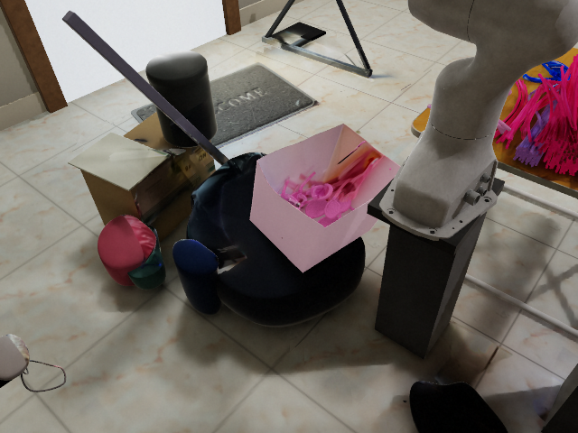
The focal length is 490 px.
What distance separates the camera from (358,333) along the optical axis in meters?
1.26

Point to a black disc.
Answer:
[277, 304]

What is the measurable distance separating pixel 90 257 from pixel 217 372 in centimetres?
56.5

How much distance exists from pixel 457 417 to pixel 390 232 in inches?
16.15

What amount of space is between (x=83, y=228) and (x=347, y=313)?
87.4 cm

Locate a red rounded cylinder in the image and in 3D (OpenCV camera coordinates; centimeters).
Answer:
(125, 232), at (-44.6, 4.3, 134.7)

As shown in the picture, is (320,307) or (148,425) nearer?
(148,425)

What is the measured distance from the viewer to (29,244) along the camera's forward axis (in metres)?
1.53

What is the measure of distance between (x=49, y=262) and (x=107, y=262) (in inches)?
11.04

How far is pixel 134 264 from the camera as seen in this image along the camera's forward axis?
1.32 meters

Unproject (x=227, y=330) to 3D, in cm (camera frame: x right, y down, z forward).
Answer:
(-16.0, 29.6, 128.3)

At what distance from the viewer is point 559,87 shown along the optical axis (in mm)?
1091

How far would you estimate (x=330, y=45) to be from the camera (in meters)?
2.39

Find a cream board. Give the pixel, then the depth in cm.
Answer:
[111, 163], 139.2 cm

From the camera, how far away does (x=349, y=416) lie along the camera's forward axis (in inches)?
43.78

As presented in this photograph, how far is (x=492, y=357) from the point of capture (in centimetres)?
120.0

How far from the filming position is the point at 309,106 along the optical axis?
2007 mm

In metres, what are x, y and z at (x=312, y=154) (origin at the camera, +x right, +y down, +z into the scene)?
(0.064, -0.166, 1.326)

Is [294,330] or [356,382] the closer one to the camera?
[356,382]
